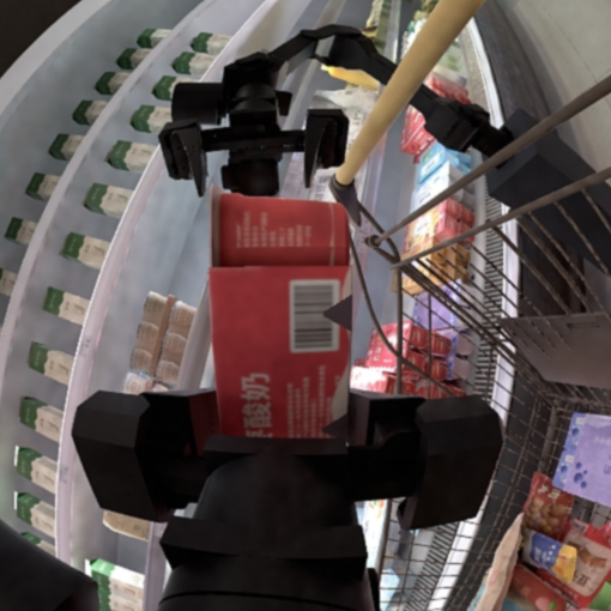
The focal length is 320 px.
Point 418,151 is more remote from the camera than point 387,509 by 66.0 centimeters.
Going straight from point 544,169 to the shopping cart at 556,360 covers 32.6 centimeters.
The range from the camera to the shopping cart at 556,360 is 31.4 centimeters.
The range from the camera to point 600,375 is 25.7 centimeters.
Comparing how far point 277,321 and point 544,169 are from the camera, the nearer is point 277,321.
